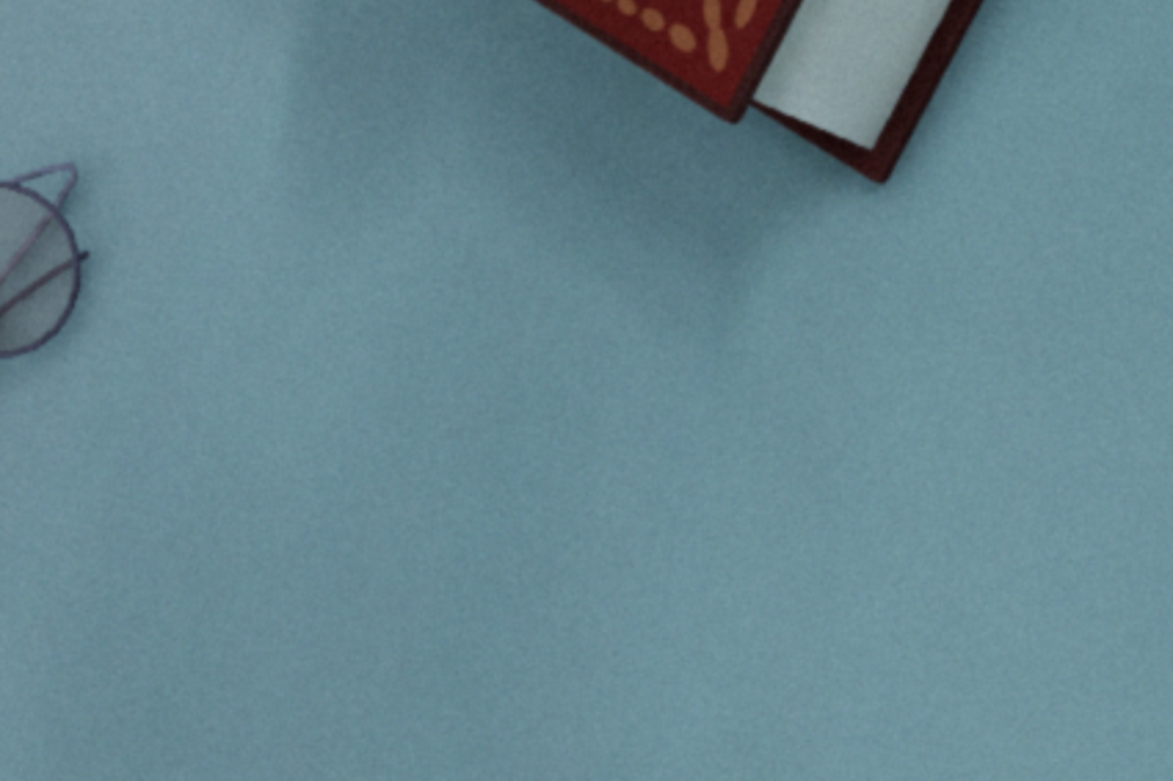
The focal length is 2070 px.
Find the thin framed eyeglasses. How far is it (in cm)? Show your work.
Pixel: (26, 244)
Edges: (28, 171), (28, 352)
Apparent size = 352 - 171 = 181 px
Real size: about 5.1 cm
Distance from the camera = focal length * real size / apparent size = 2070 * 5.1 / 181 = 58.3 cm
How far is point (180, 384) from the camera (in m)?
0.55
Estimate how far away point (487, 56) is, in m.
0.50
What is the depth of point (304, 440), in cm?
51.6
